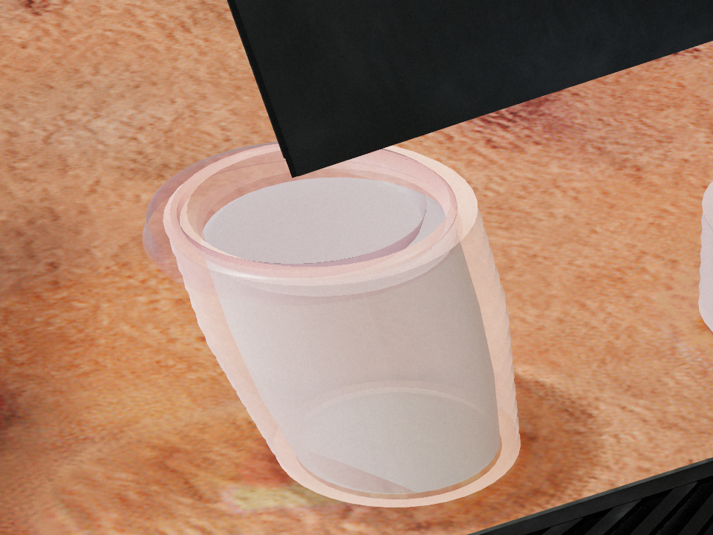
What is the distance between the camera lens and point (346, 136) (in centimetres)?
31.1

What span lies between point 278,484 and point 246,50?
21.8 cm

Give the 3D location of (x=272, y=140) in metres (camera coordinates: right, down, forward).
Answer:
(-0.016, -0.024, 0.631)

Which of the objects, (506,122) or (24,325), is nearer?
(24,325)

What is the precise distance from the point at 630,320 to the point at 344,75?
0.261 meters

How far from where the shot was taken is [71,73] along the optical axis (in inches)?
26.05

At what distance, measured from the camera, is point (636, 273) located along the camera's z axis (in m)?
0.579

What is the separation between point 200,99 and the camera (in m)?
0.649

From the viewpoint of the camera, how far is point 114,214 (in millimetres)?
604

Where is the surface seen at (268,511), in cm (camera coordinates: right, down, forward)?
(-1.3, 3.7, 51.1)

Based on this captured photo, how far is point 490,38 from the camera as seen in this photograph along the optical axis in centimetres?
30.8

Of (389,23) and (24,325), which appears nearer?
(389,23)

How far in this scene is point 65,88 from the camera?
0.655 meters

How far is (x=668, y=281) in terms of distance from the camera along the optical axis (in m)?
0.576

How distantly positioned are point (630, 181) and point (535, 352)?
0.067 meters

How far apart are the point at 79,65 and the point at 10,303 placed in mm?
102
